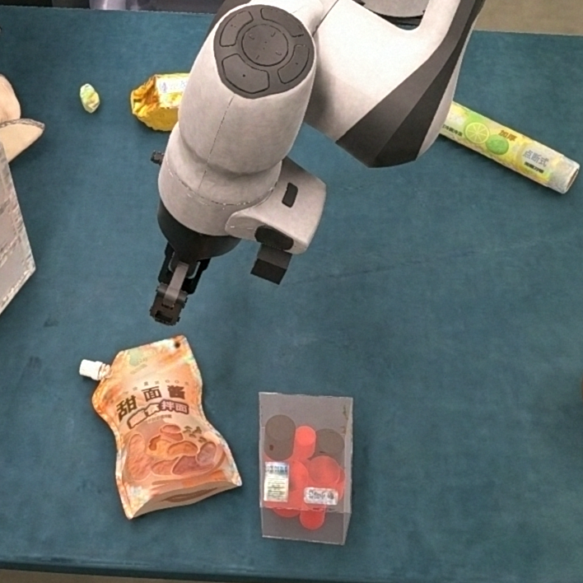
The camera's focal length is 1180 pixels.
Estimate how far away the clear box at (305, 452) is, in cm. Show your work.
Real size ≈ 13.1 cm
Endpoints: (305, 395), (305, 541)
Apparent size = 541 − 395 = 146 px
Distance from the camera = focal length × real size ÷ apparent size = 1180 × 13.1 ÷ 146 = 105.9 cm
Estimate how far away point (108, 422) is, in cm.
112.1
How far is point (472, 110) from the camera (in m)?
1.353
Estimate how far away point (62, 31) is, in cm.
141.7
